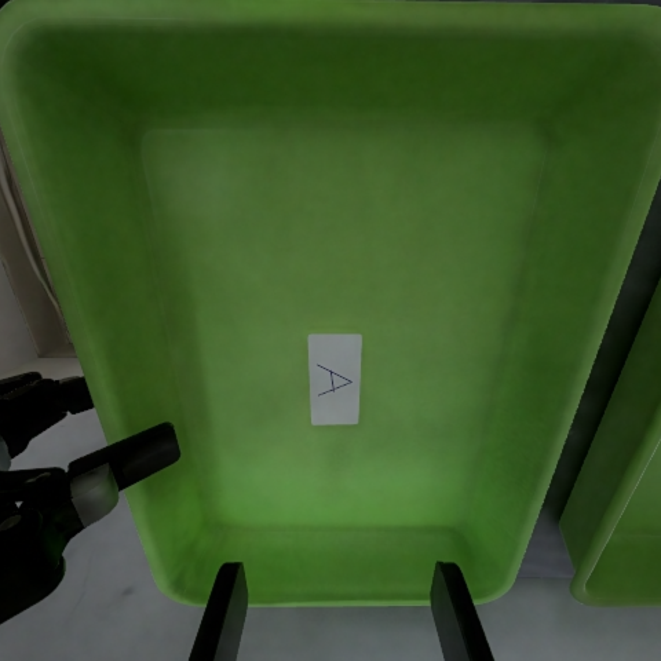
Along the approach direction, how far is the white paper card at pixel <333, 384> past the fingertips?
=> 11 cm.
In this picture, the spot at <558, 444> is left of the gripper or right?
=> The spot at <558, 444>? right.
In the image from the wrist camera, what shift lines the gripper up on the spot at <58, 160>?
=> Approximately 12 cm left and 13 cm up.
Along the approach axis only, how far from the fingertips to the spot at <58, 160>?
=> 8 cm from the fingertips.
remaining TCP advance to the spot at <488, 405>?
=> 12 cm from the fingertips.
Along the tool's pointing axis, how far past the tip is the spot at <558, 444>?
=> The spot at <558, 444> is 7 cm ahead.
